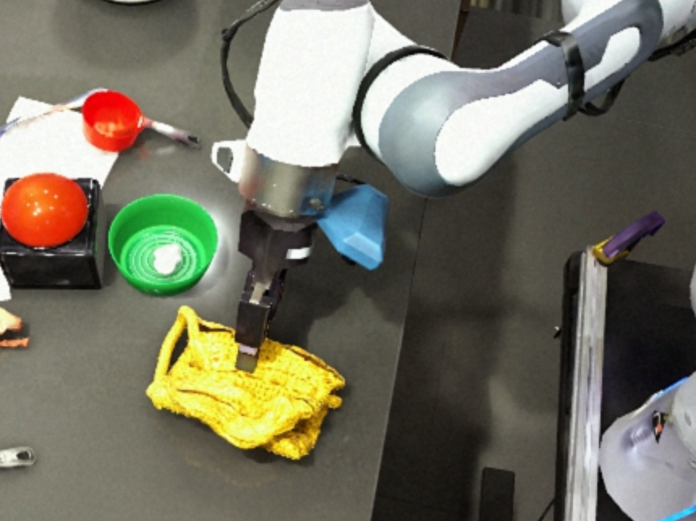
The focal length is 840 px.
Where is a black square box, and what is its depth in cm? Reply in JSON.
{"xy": [65, 216], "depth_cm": 85.8}
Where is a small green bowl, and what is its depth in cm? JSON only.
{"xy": [138, 269], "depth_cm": 94.9}
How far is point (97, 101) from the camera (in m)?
1.017
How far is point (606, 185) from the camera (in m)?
2.186
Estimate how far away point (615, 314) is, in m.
1.033
